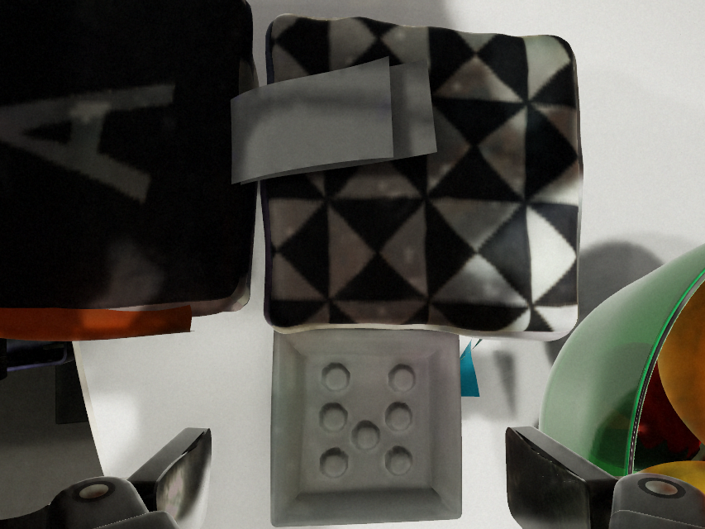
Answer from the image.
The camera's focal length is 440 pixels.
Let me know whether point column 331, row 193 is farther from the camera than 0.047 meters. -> yes
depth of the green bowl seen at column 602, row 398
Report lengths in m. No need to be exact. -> 0.12 meters or so.
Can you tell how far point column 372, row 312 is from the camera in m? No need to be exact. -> Point column 372, row 312 sits about 0.10 meters away.
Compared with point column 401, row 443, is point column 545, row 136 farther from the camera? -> no
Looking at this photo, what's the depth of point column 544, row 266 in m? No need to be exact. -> It's 0.11 meters away.
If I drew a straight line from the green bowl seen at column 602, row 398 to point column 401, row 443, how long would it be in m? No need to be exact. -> roughly 0.06 meters
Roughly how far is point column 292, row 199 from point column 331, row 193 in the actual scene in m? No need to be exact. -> Estimated: 0.01 meters.
